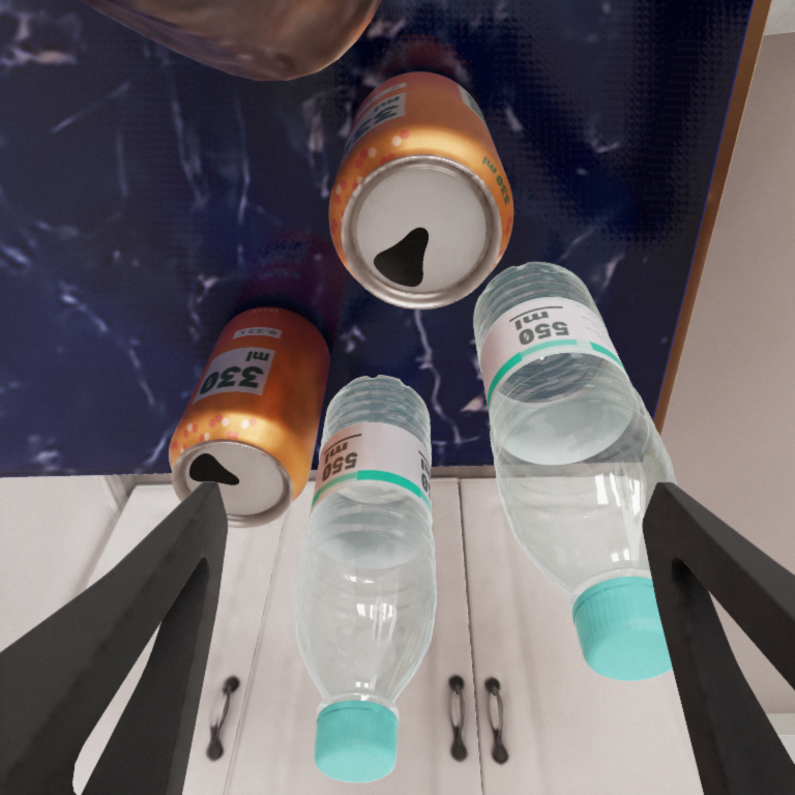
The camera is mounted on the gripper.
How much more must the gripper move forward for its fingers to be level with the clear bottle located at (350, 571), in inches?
2.7 in.
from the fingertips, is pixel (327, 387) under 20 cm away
No.
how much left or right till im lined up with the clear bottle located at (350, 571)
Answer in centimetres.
Left: 2.8 cm.
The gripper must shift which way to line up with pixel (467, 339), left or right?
Right.
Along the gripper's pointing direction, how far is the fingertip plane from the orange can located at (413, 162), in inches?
4.6 in.
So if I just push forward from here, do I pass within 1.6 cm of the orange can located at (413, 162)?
No.
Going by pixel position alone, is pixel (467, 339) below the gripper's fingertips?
No.
